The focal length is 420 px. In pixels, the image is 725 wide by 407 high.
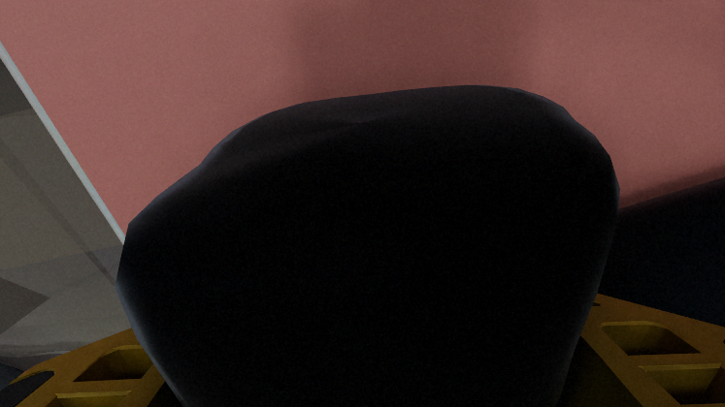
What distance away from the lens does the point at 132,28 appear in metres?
0.107

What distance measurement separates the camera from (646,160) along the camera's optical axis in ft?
0.423

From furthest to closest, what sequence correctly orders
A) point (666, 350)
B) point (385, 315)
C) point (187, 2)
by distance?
point (187, 2)
point (666, 350)
point (385, 315)

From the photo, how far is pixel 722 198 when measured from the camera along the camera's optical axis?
0.112 meters

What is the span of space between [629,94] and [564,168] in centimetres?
9.4

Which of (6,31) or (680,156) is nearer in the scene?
(6,31)

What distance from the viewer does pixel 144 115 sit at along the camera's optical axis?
0.121m

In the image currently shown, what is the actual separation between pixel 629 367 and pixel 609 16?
8.8 cm

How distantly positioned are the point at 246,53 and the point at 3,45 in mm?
63

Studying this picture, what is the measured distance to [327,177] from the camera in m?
0.046

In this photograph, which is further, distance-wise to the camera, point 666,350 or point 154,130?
point 154,130

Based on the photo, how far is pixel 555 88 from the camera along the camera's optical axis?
0.116 m

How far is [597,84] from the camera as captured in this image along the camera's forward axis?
0.379 feet

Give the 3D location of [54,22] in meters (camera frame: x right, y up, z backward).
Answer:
(-0.078, 0.046, -0.106)

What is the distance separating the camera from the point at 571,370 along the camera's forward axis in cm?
7.2

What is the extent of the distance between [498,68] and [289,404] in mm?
99

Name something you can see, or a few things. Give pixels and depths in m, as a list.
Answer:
- black rounded block (328, 276): 0.039 m

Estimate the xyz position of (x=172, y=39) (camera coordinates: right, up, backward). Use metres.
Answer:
(-0.049, 0.043, -0.109)
